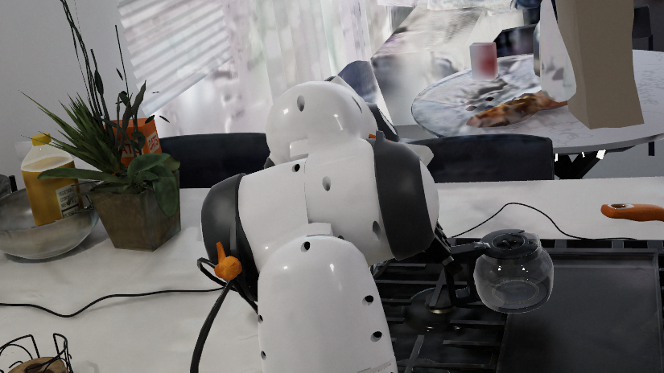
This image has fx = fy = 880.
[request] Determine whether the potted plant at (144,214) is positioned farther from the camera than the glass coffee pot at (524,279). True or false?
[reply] True
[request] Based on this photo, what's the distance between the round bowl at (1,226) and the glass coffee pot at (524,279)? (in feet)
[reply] 4.1 feet
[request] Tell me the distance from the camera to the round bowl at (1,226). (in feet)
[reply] 6.6 feet
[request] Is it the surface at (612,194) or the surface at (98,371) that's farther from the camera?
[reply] The surface at (612,194)
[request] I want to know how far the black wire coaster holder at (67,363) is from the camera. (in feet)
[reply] 4.6 feet
